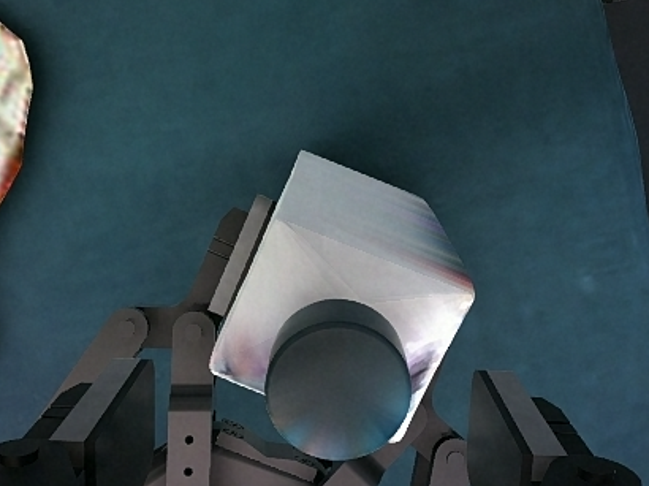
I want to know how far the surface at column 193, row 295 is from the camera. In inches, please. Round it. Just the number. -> 9
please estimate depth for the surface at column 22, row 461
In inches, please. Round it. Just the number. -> 4
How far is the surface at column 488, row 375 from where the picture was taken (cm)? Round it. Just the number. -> 14
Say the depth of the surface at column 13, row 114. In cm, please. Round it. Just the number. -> 34
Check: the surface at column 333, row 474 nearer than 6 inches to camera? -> no
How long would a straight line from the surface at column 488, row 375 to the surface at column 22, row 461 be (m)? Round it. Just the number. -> 0.08
